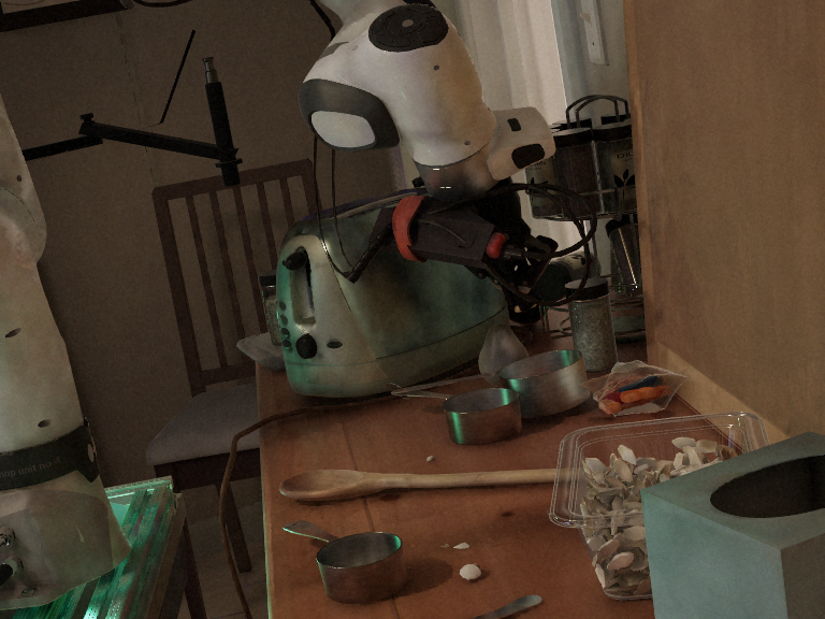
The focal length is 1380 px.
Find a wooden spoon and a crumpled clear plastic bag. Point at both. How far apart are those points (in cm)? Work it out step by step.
Wooden spoon: at (298, 485), depth ≈ 119.3 cm
Crumpled clear plastic bag: at (627, 390), depth ≈ 123.0 cm
Offset across the image ≈ 30.1 cm
Depth offset = 123.0 - 119.3 = 3.7 cm
Straight-line distance = √(offset across the image² + depth offset²) = √(30.1² + 3.7²) = 30.3 cm
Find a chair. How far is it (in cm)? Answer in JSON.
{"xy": [198, 443], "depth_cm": 289.3}
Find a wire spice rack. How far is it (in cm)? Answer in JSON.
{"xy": [628, 327], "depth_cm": 153.9}
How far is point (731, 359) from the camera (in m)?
1.11
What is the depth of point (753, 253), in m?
1.03
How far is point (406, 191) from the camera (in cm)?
158.8
